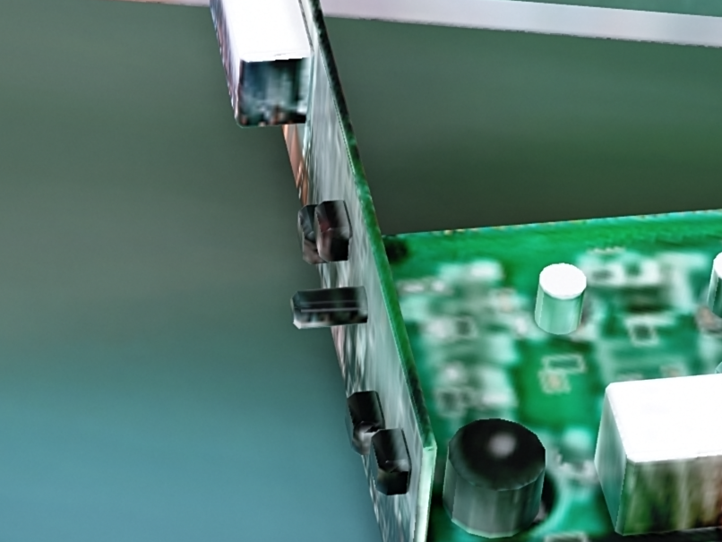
How far is the surface at (409, 417) located from the circuit board at (540, 331)?
[A] 4.1 cm
[B] 8.2 cm
[C] 16.2 cm
[A]
Find the distance between the circuit board at (540, 331) and the camera.
[A] 114.3 cm
[B] 44.3 cm
[C] 71.1 cm
[D] 27.6 cm
[B]
Determine whether the surface at (616, 435) is positioned farther from the camera than the surface at (526, 103).
[A] No
[B] Yes
[A]
Distance of the surface at (491, 356) from the lens?
[A] 43.9 cm
[B] 67.8 cm
[A]
Tell me the distance from the viewpoint to the surface at (409, 417).
[A] 4.0 cm
[B] 8.6 cm
[C] 18.7 cm
[D] 40.6 cm
[D]
How far off is the surface at (548, 397) from whoever took this picture?
[A] 43.5 cm
[B] 174.0 cm
[C] 86.9 cm
[A]
Tell me the distance from the viewpoint to the surface at (365, 267).
[A] 9.1 cm
[B] 42.8 cm
[C] 19.8 cm
[D] 4.2 cm
[B]
